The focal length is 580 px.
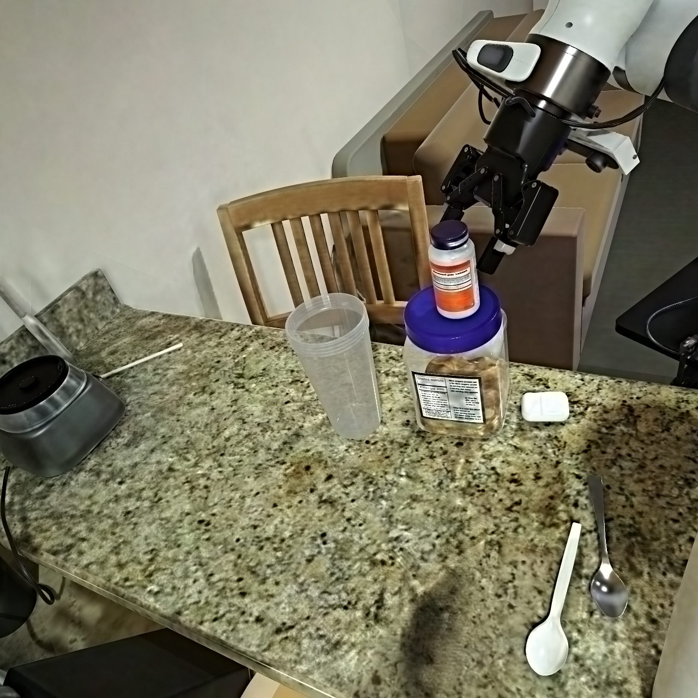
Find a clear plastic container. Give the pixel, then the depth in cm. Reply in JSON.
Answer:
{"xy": [339, 357], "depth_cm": 68.1}

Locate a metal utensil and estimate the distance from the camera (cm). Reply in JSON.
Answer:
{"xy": [606, 587], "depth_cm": 57.6}

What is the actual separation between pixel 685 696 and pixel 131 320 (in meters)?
1.066

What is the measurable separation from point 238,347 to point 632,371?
1.578 metres

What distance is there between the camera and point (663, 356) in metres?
2.068

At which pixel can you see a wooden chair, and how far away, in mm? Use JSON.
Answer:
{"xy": [257, 213], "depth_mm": 1329}

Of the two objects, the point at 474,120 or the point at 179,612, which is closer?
the point at 179,612

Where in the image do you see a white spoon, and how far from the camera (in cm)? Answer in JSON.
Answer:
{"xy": [545, 654], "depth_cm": 54.3}

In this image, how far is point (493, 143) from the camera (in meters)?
0.575

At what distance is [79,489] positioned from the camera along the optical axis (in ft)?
2.768

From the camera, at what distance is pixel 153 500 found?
31.38 inches

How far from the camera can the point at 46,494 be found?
33.51 inches

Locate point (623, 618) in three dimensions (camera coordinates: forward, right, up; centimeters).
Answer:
(55.3, 26.2, -25.6)

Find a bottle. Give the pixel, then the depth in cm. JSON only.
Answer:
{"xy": [452, 294], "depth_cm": 64.4}

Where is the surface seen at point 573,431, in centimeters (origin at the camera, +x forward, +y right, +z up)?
(72.8, 28.1, -10.3)

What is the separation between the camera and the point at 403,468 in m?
0.743

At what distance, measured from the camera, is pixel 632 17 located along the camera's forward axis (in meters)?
0.515

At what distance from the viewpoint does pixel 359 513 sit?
707 mm

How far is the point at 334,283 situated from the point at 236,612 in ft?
2.973

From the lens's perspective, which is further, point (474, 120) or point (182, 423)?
point (474, 120)

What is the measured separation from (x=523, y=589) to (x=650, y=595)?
0.118m

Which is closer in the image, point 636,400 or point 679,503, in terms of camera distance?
point 679,503
